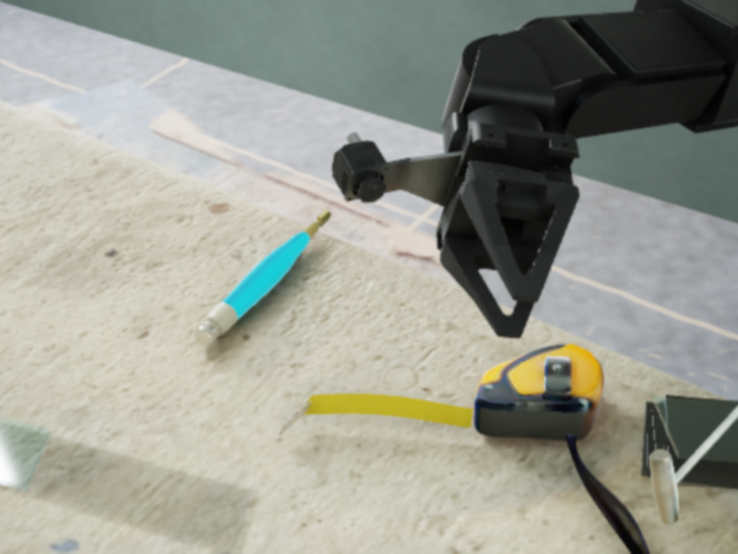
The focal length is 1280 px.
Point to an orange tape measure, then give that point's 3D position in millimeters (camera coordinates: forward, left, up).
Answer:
(503, 409), at (794, -83, -82)

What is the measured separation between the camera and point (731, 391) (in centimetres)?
205.1

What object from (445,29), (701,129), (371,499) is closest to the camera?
(371,499)

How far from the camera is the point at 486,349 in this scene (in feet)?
2.90

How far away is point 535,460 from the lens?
31.47 inches

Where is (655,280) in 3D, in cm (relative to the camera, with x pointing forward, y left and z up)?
(228.7, -51.2, -0.6)

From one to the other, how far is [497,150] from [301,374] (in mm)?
218

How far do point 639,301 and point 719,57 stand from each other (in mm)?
1363

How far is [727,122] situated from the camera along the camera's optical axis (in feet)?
3.19

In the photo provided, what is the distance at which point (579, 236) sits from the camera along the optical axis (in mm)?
2402

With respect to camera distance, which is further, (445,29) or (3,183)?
(445,29)

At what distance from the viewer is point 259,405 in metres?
0.85

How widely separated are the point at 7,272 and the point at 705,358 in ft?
4.66

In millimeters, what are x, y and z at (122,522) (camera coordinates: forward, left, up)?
(769, 147, -147)

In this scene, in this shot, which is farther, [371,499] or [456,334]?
[456,334]

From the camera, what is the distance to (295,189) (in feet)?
8.40

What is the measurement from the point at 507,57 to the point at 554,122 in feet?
0.20

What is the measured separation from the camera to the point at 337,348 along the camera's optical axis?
0.89 m
